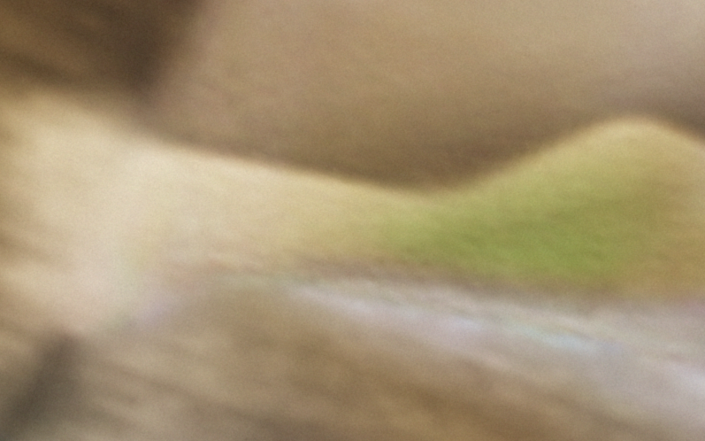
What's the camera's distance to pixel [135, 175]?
99 mm
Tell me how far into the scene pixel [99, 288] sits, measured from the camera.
104 mm
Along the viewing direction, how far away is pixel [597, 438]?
110 mm
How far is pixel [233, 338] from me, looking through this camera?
106 mm
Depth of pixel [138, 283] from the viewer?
103 mm
